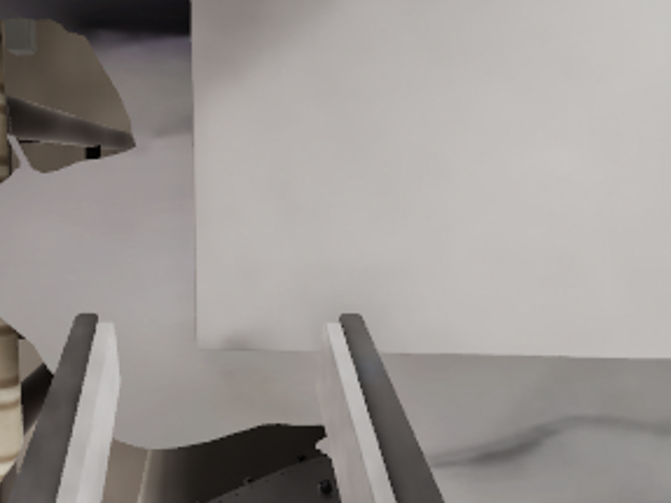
Depth comparison of the point at (206, 305) and the point at (651, 415): the farther is the point at (651, 415).
Checking the point at (473, 230) against the point at (632, 380), the one with less depth is the point at (473, 230).
Going straight from the point at (588, 403) to the point at (312, 90) covers eleven centimetres.
Of the point at (307, 71) and the point at (588, 403), the one sitting further away is the point at (588, 403).
